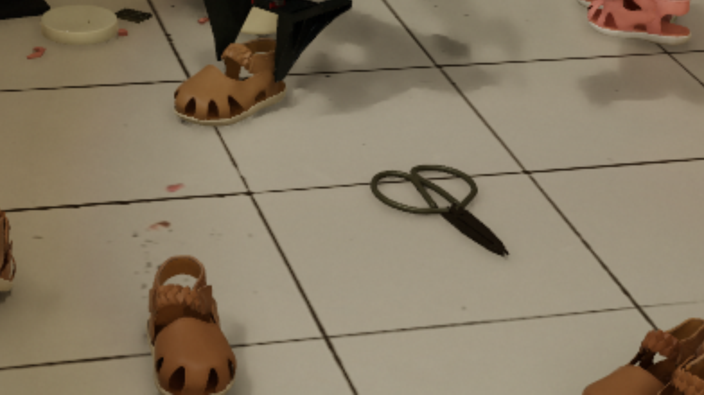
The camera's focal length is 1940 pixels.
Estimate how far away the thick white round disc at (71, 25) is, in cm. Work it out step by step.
Real span ≈ 8.9 cm
Edges: (41, 25), (116, 25)
Apparent span = 116 − 41 = 75 px
Depth = focal length × real span / apparent span = 1940 × 8.9 / 75 = 230.2 cm
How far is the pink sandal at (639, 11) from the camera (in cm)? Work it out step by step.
Real span ≈ 10.9 cm
Edges: (589, 4), (673, 17)
Apparent span = √((673 − 589)² + (17 − 4)²) = 85 px
Depth = focal length × real span / apparent span = 1940 × 10.9 / 85 = 248.8 cm
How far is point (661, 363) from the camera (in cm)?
169.4
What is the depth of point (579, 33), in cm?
247.6
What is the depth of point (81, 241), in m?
1.86
